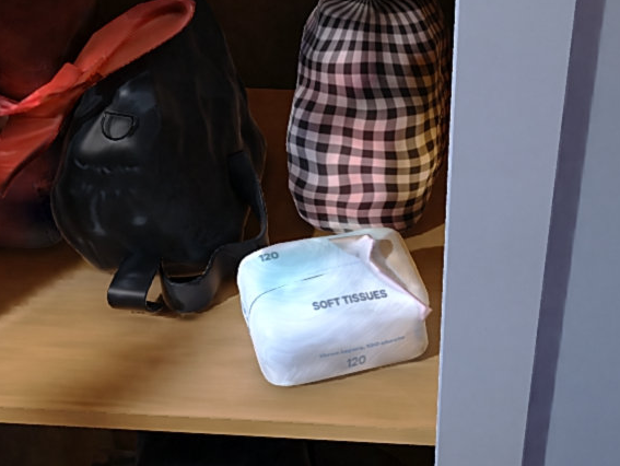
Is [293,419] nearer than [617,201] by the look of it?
No

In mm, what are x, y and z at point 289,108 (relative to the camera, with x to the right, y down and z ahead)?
(-22, -130, 1266)

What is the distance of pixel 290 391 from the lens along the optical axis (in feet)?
3.17

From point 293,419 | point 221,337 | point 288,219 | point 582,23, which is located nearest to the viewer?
point 582,23

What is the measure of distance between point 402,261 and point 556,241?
12.29 inches

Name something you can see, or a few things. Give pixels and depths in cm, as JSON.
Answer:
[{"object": "plaid bag", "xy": [377, 68], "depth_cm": 101.2}, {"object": "black handbag", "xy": [185, 116], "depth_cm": 101.2}, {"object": "white tissue pack", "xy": [310, 305], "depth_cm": 94.1}]

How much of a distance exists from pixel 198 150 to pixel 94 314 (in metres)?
0.17

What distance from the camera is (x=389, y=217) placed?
1067mm

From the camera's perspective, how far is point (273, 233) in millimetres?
1113

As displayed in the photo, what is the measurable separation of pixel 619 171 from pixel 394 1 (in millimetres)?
430

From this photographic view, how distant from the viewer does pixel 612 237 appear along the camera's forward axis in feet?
2.18

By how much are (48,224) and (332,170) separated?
0.853 feet

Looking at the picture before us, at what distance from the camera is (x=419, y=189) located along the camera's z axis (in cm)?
106.2

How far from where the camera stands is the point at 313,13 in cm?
106.3

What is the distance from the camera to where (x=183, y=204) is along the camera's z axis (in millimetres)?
1004

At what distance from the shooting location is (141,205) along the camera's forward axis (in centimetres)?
99.1

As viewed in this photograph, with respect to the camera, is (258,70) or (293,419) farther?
(258,70)

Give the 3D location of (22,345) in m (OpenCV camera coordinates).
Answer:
(-0.238, 0.093, 1.017)
